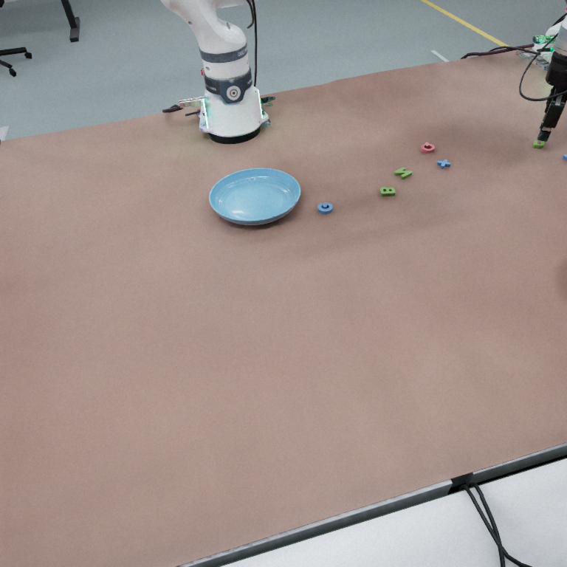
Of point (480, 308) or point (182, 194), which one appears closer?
point (480, 308)

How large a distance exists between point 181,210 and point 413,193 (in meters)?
0.51

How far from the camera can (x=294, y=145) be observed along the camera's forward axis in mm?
1197

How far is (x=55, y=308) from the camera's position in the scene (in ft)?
2.78

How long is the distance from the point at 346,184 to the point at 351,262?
259 mm

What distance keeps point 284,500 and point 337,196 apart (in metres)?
0.65

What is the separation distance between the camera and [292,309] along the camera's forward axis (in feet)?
2.65

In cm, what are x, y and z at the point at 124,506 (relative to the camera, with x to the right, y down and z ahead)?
(-20.2, 28.3, 59.5)

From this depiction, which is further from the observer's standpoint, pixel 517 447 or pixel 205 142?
pixel 205 142

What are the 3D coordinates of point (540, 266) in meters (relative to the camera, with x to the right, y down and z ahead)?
(0.461, -0.030, 0.841)

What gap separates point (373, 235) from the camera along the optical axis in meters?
0.93

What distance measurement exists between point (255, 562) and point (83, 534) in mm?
214

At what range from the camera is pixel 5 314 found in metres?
0.84

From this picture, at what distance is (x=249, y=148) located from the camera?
3.951 feet

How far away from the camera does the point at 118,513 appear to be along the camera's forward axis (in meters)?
0.59

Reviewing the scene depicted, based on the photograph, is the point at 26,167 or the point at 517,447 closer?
the point at 517,447

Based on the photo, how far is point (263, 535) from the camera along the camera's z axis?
0.56 meters

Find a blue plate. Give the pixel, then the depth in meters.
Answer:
(280, 190), 1.054 meters
